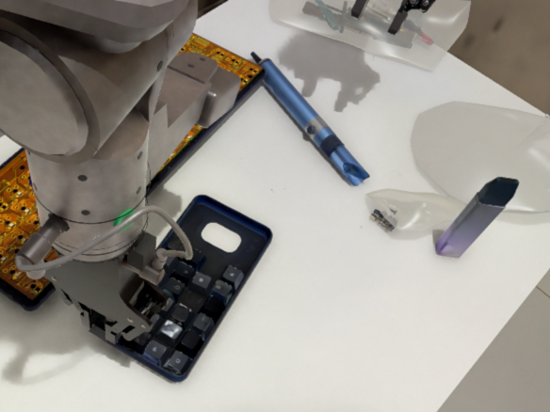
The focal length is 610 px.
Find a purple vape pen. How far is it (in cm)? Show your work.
Pixel: (469, 217)
Edge pixels: (455, 218), (478, 236)
Span in pixels = √((478 - 455)² + (236 - 218)²) = 29 px
Physical span ≈ 2.6 cm
Depth = focal length × physical span / span in pixels = 610 × 2.6 / 29 = 54.7 cm
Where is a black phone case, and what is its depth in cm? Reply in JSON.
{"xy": [205, 212], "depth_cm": 56.8}
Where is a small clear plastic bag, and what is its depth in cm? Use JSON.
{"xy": [410, 208], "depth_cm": 56.1}
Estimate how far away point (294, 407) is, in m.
0.483
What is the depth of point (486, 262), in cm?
57.2
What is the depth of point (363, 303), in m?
0.537
